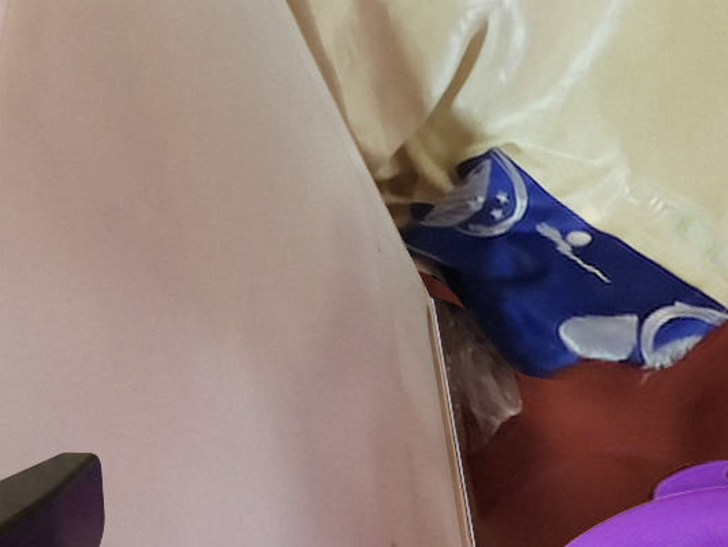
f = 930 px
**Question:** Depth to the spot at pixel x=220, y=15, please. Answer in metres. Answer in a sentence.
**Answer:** Relative to the camera, the spot at pixel x=220, y=15 sits at a depth of 0.568 metres.

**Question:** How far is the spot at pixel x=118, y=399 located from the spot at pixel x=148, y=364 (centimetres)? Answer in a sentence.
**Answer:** The distance of the spot at pixel x=118, y=399 from the spot at pixel x=148, y=364 is about 3.1 centimetres.

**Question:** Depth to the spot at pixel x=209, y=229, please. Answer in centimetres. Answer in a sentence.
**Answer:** The spot at pixel x=209, y=229 appears at a camera distance of 45.1 centimetres.

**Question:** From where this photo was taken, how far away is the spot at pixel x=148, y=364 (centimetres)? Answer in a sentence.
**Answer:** From the viewpoint of this photo, the spot at pixel x=148, y=364 is 34.9 centimetres away.

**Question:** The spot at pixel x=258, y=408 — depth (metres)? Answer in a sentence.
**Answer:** From the lens, the spot at pixel x=258, y=408 is about 0.452 metres away.

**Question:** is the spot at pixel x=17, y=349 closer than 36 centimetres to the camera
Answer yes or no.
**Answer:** yes

